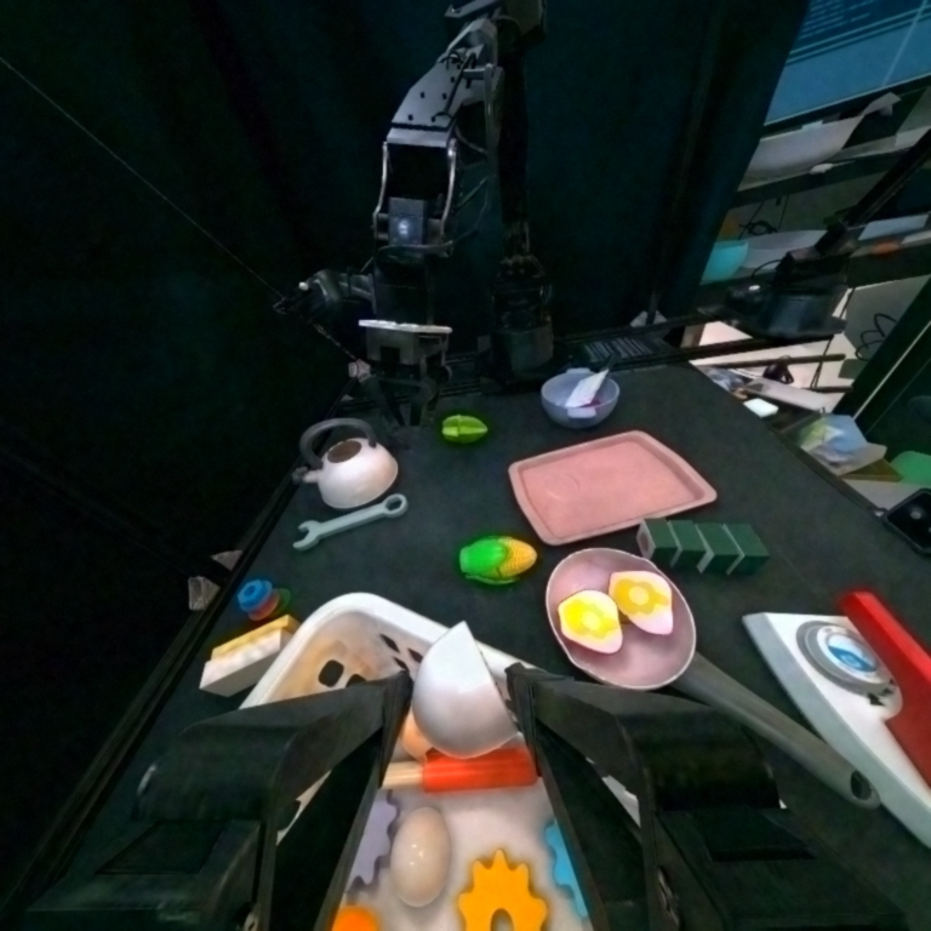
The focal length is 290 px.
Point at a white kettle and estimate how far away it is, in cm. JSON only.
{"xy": [353, 489], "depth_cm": 41.4}
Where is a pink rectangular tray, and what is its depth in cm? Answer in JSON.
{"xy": [610, 478], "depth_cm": 39.6}
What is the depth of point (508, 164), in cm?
43.8
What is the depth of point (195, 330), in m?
0.388
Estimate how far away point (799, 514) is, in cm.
31.8
